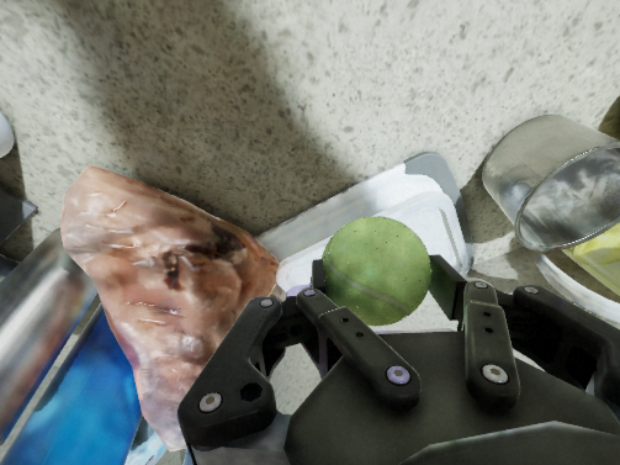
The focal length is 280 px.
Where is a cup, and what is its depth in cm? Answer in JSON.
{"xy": [565, 207], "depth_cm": 27.7}
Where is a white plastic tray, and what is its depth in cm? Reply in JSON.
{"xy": [324, 215], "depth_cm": 30.5}
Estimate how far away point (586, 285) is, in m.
0.311
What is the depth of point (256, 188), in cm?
28.4
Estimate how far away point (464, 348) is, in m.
0.089
